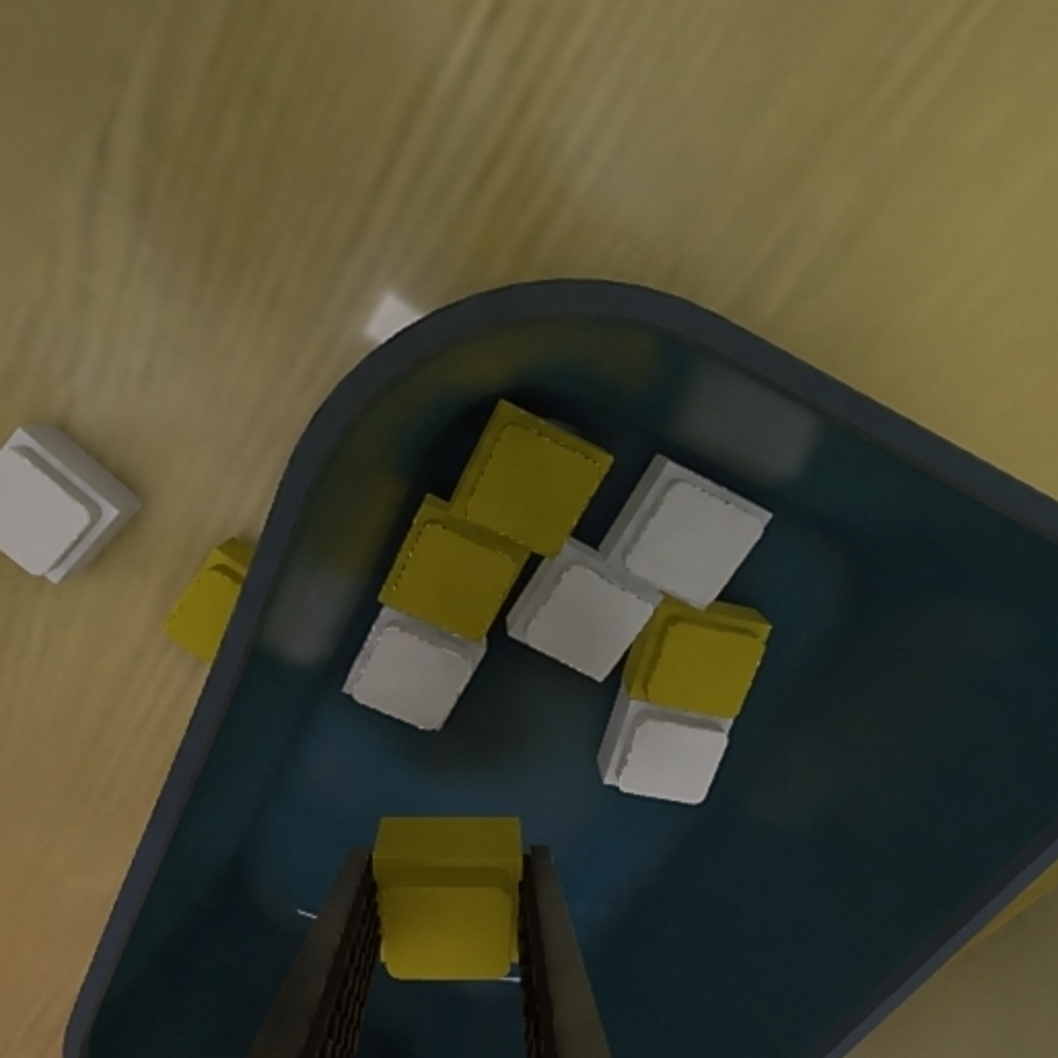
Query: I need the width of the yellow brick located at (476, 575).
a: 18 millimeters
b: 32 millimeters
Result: b
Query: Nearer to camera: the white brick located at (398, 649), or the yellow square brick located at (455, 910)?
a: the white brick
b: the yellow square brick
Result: b
